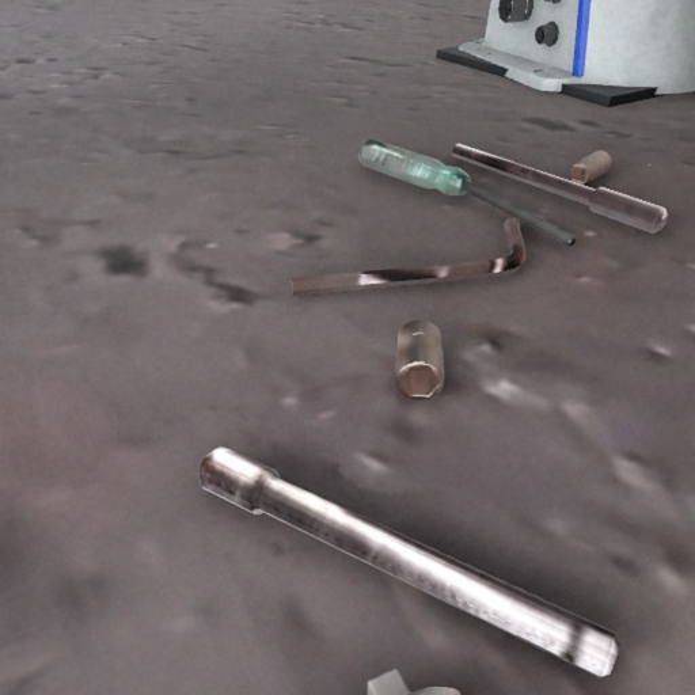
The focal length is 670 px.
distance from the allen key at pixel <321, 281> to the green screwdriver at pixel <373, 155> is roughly 133 mm
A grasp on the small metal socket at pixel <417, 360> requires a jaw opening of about 14 mm.
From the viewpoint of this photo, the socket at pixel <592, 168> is 346 mm away.
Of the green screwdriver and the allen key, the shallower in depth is the allen key.
